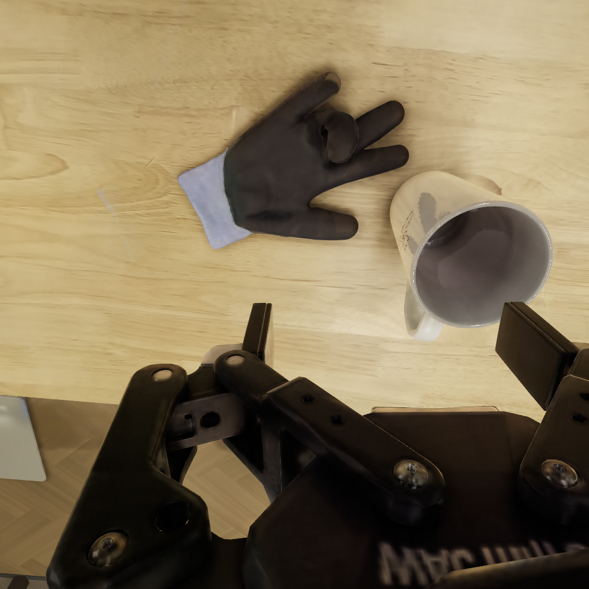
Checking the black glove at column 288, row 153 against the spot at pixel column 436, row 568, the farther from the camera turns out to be the black glove at column 288, row 153.
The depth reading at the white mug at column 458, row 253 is 13.7 inches.
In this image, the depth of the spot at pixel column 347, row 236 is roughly 14.4 inches.
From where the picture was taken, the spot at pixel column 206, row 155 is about 13.9 inches away.
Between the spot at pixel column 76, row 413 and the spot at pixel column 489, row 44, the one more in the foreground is the spot at pixel column 489, row 44.
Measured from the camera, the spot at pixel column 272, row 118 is 12.8 inches away.
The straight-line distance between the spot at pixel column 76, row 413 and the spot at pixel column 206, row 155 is 53.1 inches.
